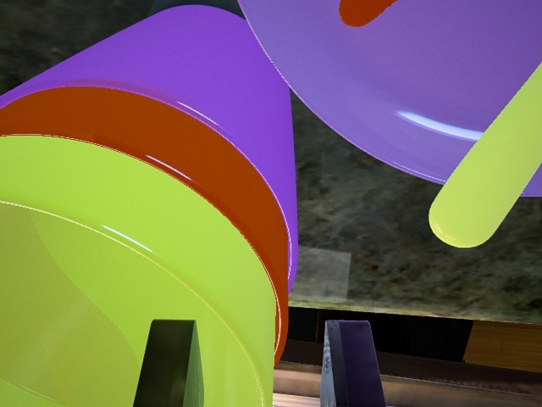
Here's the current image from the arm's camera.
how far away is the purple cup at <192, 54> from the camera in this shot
120 mm
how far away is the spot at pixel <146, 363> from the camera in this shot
82 mm
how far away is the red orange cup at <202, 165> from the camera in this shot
90 mm
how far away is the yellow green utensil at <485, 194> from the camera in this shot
162 mm
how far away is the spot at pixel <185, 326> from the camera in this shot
88 mm
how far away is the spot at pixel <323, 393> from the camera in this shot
97 mm
